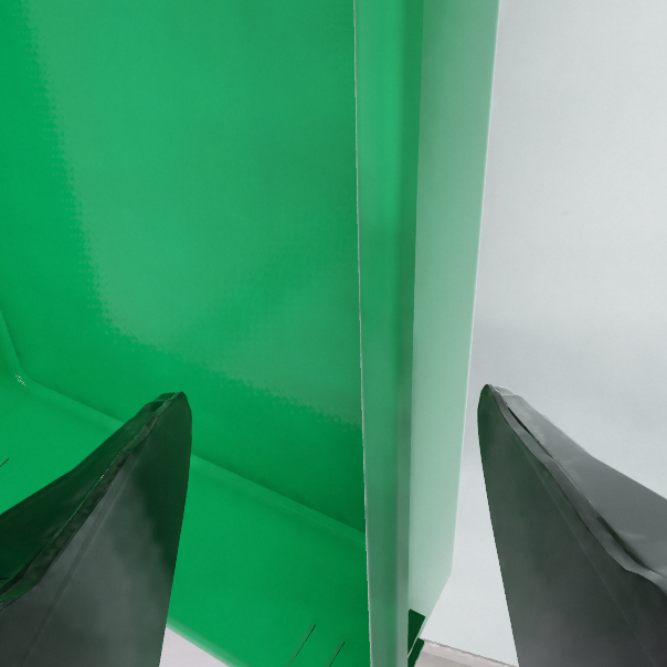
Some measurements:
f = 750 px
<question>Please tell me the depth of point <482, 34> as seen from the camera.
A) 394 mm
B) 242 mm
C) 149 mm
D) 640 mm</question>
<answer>C</answer>
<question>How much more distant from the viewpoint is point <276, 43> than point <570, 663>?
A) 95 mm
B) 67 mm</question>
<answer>A</answer>
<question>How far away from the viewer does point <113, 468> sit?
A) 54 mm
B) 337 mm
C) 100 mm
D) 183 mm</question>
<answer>C</answer>
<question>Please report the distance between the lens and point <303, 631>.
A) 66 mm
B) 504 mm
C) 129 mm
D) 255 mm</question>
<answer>D</answer>
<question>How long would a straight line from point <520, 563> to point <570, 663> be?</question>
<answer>23 mm.</answer>
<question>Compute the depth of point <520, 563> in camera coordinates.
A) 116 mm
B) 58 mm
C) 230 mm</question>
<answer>A</answer>
